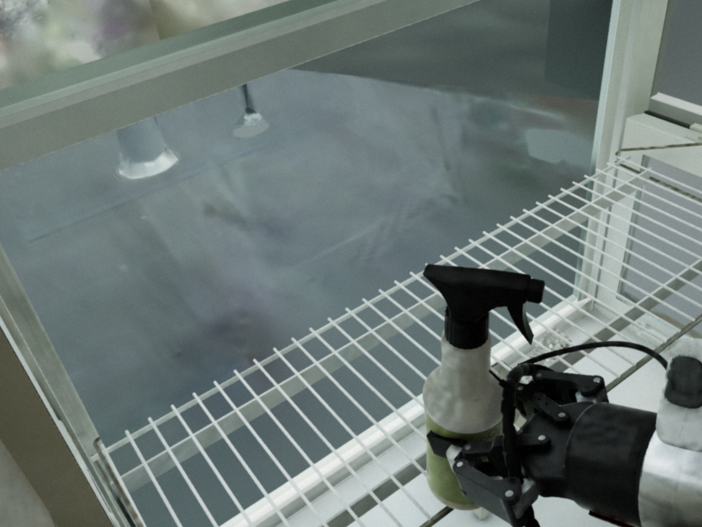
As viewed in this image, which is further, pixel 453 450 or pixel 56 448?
pixel 453 450

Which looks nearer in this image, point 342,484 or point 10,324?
point 10,324

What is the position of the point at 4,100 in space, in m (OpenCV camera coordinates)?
(-0.252, -0.118, 0.499)

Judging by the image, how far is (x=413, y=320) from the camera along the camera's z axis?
819mm

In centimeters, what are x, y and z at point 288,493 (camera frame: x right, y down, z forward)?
(-8.9, 32.8, 97.2)

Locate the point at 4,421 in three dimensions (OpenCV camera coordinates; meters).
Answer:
(-0.138, 0.063, 0.272)

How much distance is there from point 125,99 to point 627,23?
2.268ft

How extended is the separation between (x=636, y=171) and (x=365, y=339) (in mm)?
524

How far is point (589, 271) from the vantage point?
118.4 cm

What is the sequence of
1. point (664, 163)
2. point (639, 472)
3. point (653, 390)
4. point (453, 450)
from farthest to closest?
1. point (653, 390)
2. point (664, 163)
3. point (453, 450)
4. point (639, 472)

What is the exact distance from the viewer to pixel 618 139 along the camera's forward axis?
1.03m

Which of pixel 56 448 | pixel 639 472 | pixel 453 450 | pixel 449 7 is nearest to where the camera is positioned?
pixel 56 448

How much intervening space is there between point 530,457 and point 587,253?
753mm

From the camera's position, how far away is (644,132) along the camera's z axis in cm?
99.3

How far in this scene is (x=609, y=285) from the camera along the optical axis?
1.18 metres

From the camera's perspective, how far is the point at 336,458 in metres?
1.01

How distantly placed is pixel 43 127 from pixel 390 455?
2.297 ft

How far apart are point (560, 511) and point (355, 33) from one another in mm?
687

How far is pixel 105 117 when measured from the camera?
22.23 inches

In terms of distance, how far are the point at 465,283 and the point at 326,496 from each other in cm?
63.5

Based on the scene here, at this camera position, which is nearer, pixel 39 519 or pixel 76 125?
pixel 39 519

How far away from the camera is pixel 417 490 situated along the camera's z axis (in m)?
0.98

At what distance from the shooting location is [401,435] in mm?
1047
